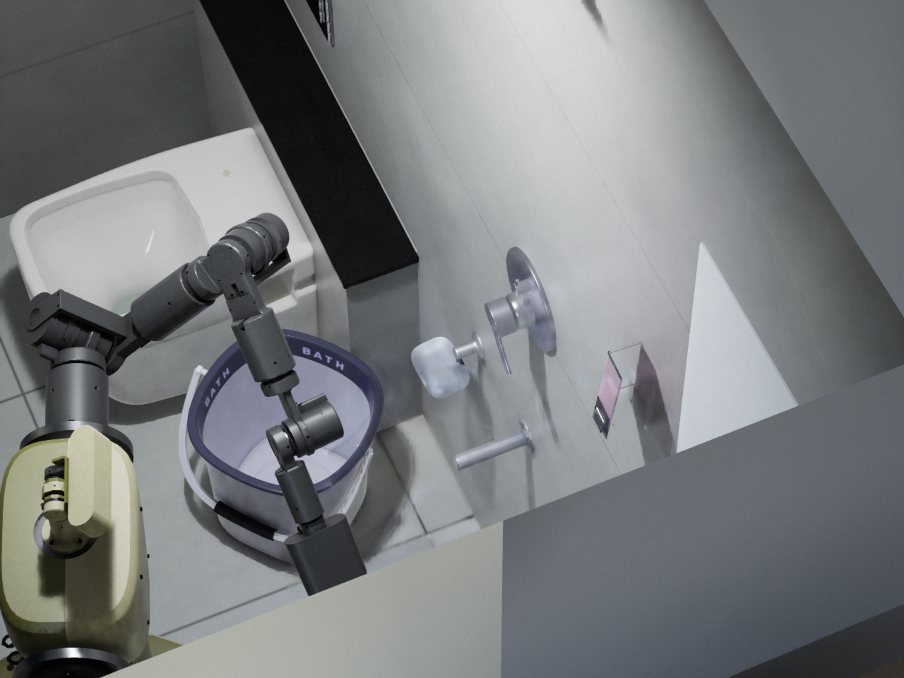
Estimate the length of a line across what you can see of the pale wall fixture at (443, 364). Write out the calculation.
Real size ≈ 12.4 cm
Opposite edges: (419, 377), (483, 346)
Size in the image = √((483 - 419)² + (377 - 346)²) = 71 px
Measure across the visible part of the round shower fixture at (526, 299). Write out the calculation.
Real size ≈ 16.7 cm
Opposite edges: (507, 250), (547, 350)
Size in the image = √((547 - 507)² + (350 - 250)²) = 108 px
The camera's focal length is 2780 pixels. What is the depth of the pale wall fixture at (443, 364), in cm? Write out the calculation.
Depth = focal length × real size / size in the image = 2780 × 12.4 / 71 = 485.5 cm
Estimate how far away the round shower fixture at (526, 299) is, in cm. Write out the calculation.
Depth = focal length × real size / size in the image = 2780 × 16.7 / 108 = 429.9 cm
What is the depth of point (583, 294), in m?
4.01
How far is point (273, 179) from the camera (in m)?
5.22
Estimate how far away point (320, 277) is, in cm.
516.6
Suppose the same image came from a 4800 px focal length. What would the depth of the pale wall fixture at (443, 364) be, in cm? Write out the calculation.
Depth = focal length × real size / size in the image = 4800 × 12.4 / 71 = 838.3 cm
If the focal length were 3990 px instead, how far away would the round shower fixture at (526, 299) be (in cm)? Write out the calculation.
Depth = focal length × real size / size in the image = 3990 × 16.7 / 108 = 617.0 cm
